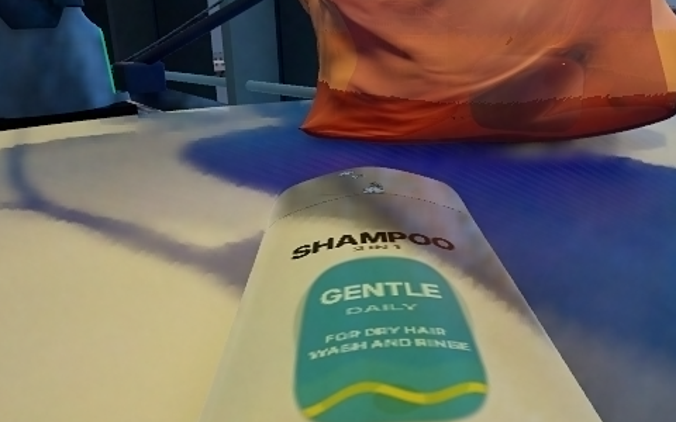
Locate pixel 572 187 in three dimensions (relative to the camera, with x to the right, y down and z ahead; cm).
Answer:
(9.0, -0.9, 22.4)

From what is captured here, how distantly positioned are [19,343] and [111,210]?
0.090m

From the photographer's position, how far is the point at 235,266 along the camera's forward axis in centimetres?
16.4

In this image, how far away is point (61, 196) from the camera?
23.3cm

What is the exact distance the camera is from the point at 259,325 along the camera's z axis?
0.080 metres

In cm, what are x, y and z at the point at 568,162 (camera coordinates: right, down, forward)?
(10.4, -2.2, 26.1)

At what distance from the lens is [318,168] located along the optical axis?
0.864ft

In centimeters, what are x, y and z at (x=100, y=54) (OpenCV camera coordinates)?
(-26.2, -17.4, 67.6)

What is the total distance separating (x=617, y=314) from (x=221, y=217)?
0.127m

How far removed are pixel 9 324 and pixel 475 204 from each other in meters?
0.142

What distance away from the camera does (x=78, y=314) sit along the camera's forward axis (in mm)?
141

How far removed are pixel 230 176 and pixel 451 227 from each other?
0.161 meters

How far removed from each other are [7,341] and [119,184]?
0.400 ft

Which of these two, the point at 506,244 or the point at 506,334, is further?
the point at 506,244

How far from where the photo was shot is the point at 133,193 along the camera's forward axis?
9.20 inches

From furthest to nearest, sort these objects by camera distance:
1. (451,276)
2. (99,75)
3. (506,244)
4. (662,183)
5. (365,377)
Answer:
(99,75)
(662,183)
(506,244)
(451,276)
(365,377)

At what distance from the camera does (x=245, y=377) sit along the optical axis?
6.8 centimetres

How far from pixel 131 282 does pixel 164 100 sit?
952mm

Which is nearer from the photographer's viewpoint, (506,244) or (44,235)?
(506,244)

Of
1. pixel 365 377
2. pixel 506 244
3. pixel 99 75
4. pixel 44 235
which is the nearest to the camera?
pixel 365 377

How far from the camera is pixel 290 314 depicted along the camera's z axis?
0.079 m

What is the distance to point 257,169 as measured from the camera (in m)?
0.264
